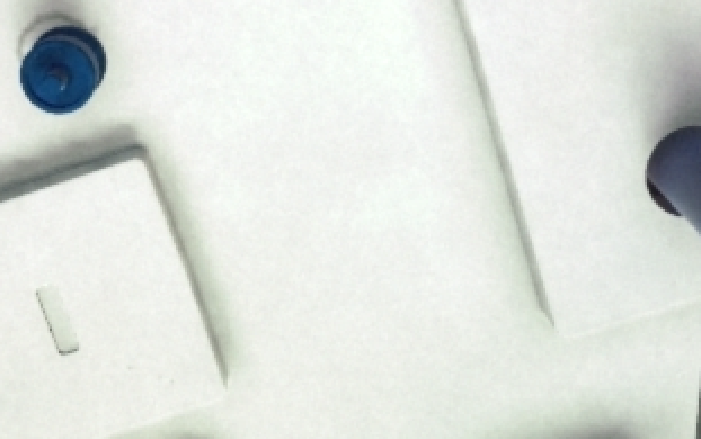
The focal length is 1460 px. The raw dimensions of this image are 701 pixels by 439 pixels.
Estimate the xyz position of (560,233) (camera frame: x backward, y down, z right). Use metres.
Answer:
(-0.273, 0.003, 0.039)

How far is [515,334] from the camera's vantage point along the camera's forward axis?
293mm

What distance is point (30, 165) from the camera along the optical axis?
0.911 ft

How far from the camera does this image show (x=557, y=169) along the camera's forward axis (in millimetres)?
269

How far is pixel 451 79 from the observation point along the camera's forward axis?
278 millimetres

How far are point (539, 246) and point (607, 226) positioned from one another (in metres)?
0.01

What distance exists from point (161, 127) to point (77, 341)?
1.73 inches

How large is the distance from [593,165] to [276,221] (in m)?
0.06

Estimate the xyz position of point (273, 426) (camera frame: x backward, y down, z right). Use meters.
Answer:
(-0.295, 0.042, -0.016)

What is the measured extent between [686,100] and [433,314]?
0.07 m

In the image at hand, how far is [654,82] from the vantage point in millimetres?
266

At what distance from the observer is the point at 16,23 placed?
0.887ft

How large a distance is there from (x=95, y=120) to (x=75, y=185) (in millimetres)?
14

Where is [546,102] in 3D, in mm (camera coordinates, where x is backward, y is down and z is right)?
(-266, -21, 35)

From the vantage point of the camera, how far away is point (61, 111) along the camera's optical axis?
260mm

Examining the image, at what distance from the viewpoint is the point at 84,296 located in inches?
10.88

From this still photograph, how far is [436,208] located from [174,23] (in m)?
0.06

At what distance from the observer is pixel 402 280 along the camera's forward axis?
0.29 m
